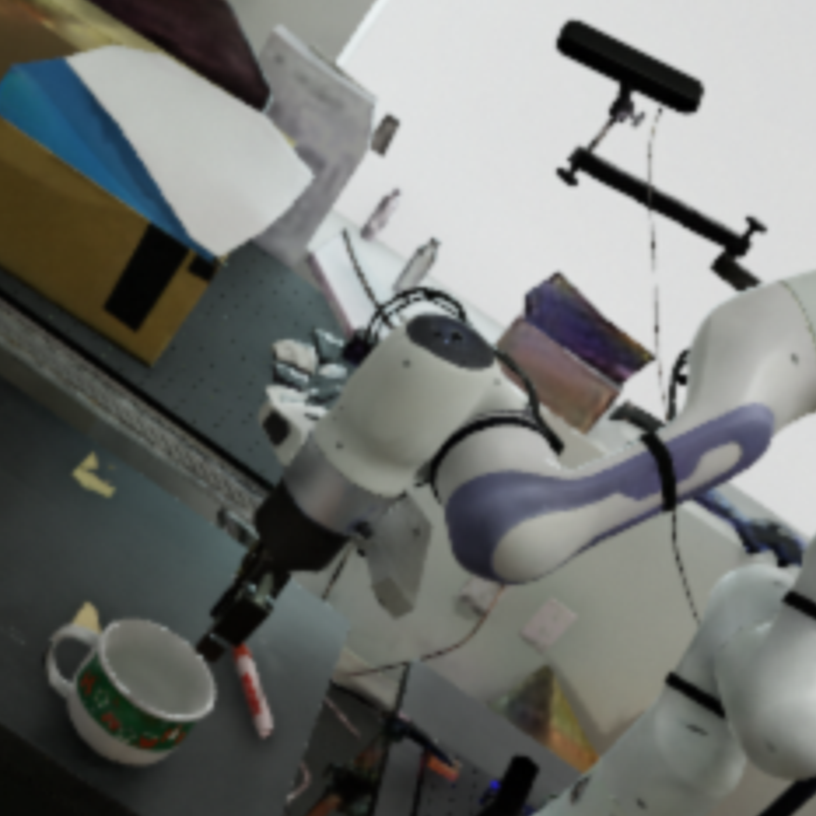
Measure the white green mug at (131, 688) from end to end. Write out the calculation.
Actual size ≈ 14.1 cm
Endpoints: (70, 627), (181, 738)
Size in pixels = √((181 − 70)² + (738 − 627)²) = 157 px
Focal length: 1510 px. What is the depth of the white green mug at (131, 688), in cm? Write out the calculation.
Depth = focal length × actual size ÷ size in pixels = 1510 × 14.1 ÷ 157 = 135.6 cm
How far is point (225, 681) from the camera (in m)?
1.57
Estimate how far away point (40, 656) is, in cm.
142.4
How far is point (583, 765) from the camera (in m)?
2.97
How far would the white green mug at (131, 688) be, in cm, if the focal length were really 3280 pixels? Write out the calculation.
Depth = focal length × actual size ÷ size in pixels = 3280 × 14.1 ÷ 157 = 294.6 cm
